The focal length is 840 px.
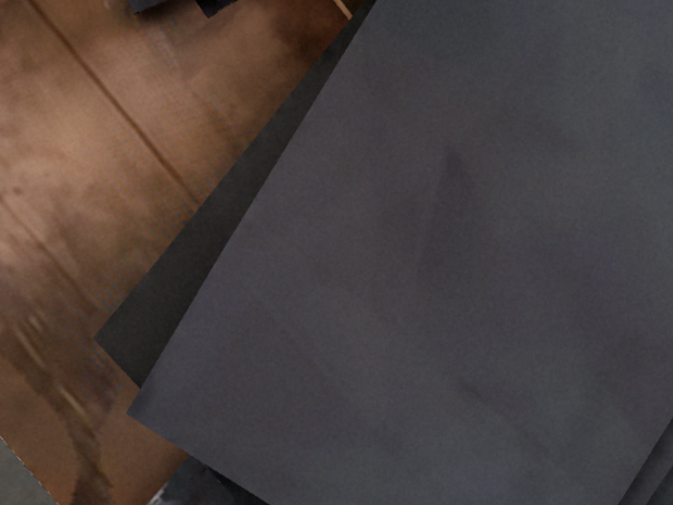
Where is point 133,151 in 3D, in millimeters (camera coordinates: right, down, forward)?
(-77, -38, 323)

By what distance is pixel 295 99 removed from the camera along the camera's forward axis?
283mm

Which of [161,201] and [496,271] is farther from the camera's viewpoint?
[161,201]

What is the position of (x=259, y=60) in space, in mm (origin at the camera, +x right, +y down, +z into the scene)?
(-29, -73, 323)

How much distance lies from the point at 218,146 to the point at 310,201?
0.101 metres

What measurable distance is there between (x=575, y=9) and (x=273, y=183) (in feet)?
0.315

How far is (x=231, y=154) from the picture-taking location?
0.324m

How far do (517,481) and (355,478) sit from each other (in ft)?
0.147

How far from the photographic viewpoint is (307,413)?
0.232 m

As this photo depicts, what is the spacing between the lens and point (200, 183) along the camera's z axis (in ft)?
1.061

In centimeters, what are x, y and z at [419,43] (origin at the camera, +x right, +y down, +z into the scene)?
(2.3, -5.7, 23.5)

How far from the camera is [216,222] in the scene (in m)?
0.282

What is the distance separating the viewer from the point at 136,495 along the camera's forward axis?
12.83 inches

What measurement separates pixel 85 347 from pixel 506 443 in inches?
6.80

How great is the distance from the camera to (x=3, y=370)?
0.323 metres

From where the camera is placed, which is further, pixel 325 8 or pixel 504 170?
pixel 325 8

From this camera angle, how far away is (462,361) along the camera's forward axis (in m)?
0.231

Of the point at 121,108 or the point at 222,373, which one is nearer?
the point at 222,373

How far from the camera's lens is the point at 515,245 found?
232 mm

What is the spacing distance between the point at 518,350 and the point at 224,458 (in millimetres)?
87

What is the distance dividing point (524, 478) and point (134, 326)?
0.445 ft
